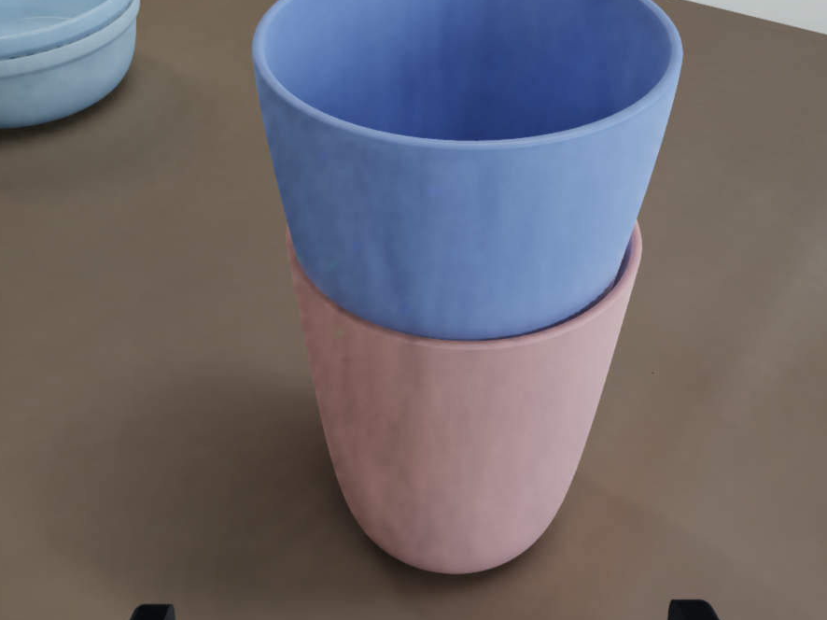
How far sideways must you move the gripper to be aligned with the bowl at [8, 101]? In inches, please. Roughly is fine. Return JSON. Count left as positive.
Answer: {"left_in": 7}
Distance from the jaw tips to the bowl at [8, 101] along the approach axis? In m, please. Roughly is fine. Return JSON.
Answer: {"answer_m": 0.27}
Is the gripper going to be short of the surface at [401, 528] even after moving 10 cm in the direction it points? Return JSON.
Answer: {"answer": false}
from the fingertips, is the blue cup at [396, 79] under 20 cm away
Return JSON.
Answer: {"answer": true}
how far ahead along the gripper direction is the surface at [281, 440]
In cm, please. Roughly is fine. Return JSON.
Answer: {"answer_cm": 12}
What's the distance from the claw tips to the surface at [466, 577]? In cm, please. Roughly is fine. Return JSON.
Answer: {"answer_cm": 9}
